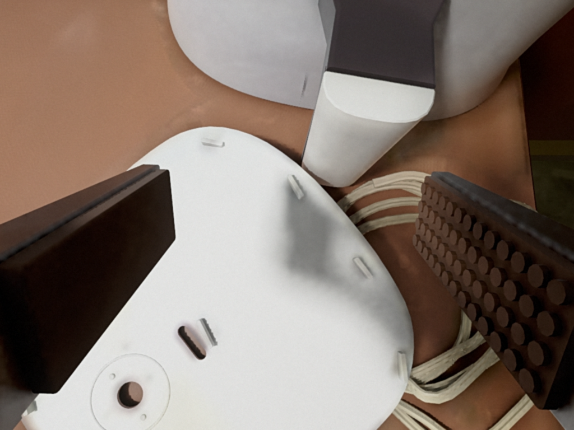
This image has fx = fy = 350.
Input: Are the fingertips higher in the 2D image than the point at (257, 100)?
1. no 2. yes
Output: 1
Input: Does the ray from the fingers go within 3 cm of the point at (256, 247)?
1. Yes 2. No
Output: 2
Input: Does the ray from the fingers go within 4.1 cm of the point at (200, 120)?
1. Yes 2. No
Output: 2
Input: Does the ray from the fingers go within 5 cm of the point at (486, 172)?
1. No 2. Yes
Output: 1
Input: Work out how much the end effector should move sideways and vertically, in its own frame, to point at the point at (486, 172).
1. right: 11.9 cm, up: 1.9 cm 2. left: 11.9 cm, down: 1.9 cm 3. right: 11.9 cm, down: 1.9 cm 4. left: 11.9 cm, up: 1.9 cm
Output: 3
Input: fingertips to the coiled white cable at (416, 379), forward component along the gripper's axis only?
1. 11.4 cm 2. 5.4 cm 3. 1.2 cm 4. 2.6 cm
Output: 2
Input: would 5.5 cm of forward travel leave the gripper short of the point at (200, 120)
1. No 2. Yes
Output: 2
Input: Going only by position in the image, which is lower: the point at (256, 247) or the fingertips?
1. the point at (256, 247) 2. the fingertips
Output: 1
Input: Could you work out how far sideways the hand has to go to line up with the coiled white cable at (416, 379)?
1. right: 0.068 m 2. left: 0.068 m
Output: 1
